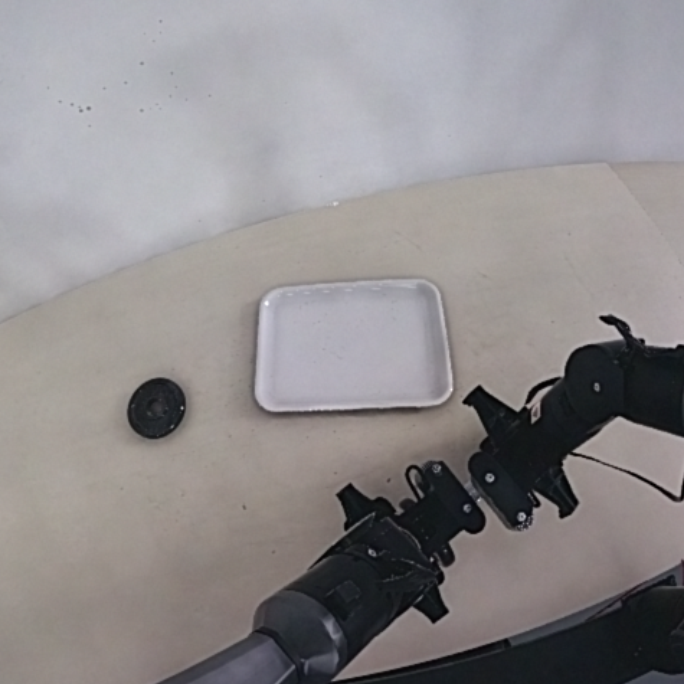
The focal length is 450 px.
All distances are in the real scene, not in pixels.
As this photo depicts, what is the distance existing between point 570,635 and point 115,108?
0.86 m

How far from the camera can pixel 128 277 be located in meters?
0.74

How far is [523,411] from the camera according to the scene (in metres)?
0.40

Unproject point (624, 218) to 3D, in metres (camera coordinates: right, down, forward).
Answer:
(0.534, -0.251, 0.726)

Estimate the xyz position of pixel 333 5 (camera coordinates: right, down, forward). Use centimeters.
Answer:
(1.0, -42.9, 46.7)

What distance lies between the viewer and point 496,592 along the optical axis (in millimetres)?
461

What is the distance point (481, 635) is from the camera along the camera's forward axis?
437 mm

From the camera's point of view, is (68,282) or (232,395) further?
(68,282)

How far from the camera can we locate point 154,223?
2.265ft

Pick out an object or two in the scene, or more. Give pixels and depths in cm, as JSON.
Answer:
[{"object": "white tray", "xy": [366, 337], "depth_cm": 63.1}, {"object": "black plate", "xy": [141, 399], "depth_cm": 60.6}]

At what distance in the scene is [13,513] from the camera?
1.773ft

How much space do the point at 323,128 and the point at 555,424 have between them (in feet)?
1.70

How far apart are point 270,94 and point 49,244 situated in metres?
0.43

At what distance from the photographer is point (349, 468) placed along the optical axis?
0.55 meters

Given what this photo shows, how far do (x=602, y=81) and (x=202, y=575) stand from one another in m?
1.01

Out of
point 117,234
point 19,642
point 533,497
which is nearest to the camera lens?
point 533,497

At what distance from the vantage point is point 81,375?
65.0cm

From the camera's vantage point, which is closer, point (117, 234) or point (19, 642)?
point (19, 642)
